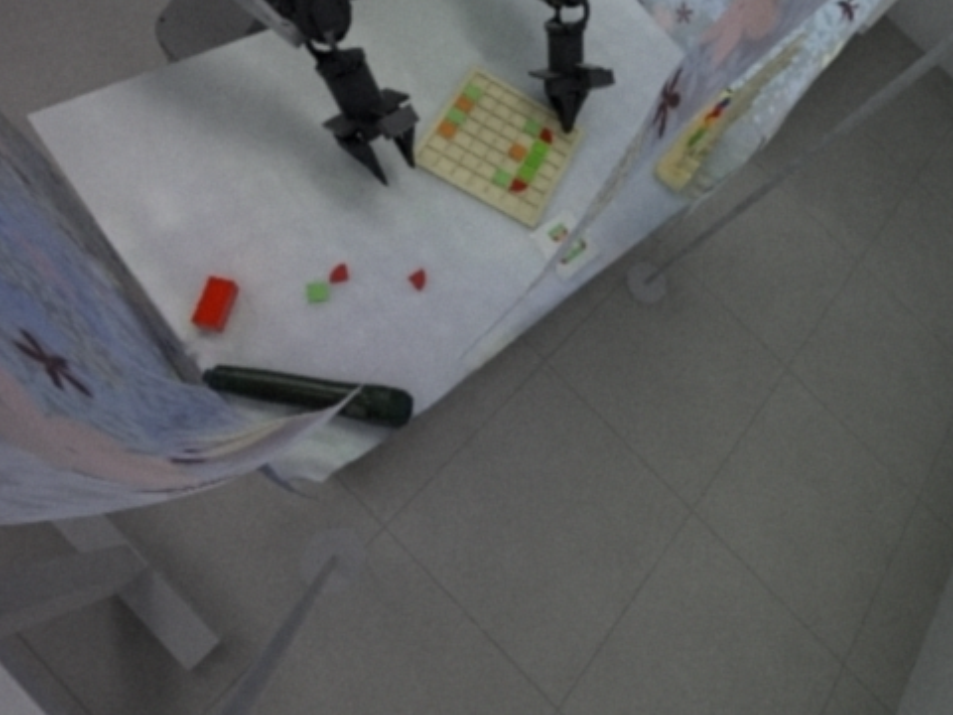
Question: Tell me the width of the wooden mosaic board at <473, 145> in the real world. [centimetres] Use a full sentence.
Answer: The width across the wooden mosaic board at <473, 145> works out to 21.6 cm.

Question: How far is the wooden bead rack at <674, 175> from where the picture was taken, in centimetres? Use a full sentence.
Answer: The wooden bead rack at <674, 175> sits 93.1 cm from the camera.

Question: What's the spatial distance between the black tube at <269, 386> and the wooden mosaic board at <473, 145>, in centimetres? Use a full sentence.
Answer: Going straight from the black tube at <269, 386> to the wooden mosaic board at <473, 145> covers 46.6 cm.

